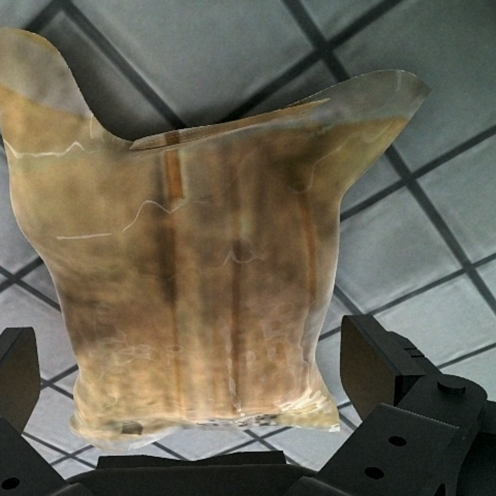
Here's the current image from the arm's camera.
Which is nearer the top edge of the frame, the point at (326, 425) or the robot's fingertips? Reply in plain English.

The robot's fingertips are nearer the top of the frame than the point at (326, 425).

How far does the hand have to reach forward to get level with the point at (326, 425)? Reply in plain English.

About 3.7 cm along the axis.

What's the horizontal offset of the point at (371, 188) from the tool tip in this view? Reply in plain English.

Probably 5.2 cm to the right.

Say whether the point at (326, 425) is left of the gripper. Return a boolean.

False

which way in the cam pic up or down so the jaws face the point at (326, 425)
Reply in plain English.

Down, in the image.

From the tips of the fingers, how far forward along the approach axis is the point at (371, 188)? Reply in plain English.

Around 0.8 cm to go.

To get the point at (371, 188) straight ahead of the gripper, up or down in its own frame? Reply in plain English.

The gripper should go up.

